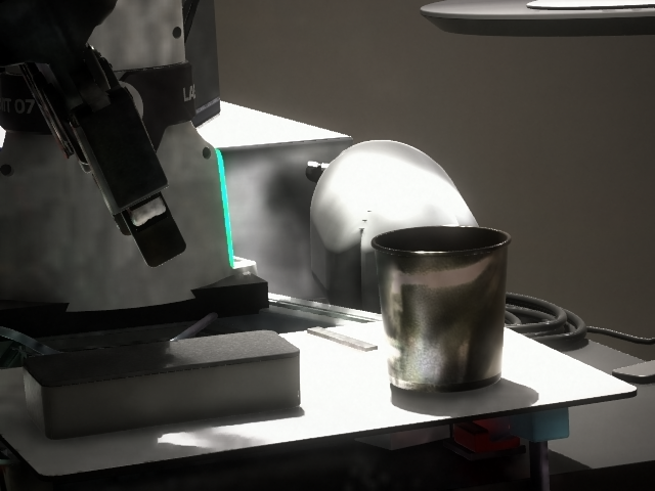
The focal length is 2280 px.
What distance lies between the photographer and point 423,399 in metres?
1.10

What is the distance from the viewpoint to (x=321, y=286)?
155.4cm

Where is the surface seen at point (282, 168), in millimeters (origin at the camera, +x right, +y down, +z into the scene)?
(-33, -57, 1679)

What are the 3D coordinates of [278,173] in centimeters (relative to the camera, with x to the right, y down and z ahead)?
(-3.6, -5.3, 167.9)

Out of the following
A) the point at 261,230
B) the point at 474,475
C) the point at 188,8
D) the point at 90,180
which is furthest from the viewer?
the point at 261,230

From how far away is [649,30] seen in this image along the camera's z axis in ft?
7.26

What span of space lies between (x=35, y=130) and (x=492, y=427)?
352 mm

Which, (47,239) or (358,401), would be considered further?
(47,239)

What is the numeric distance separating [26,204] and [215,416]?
329mm

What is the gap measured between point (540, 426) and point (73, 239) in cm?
35.7

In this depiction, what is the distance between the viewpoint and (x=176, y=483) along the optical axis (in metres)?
1.18

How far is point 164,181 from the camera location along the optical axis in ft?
3.61

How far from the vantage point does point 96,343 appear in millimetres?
1429

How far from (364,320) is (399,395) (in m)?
0.22

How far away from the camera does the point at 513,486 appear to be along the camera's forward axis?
45.24 inches

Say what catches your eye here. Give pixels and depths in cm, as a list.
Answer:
- steel cup [466,273]: 109.4 cm
- grey block [121,373]: 106.1 cm

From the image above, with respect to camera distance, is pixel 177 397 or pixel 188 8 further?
pixel 188 8

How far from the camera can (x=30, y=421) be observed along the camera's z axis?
1.09 metres
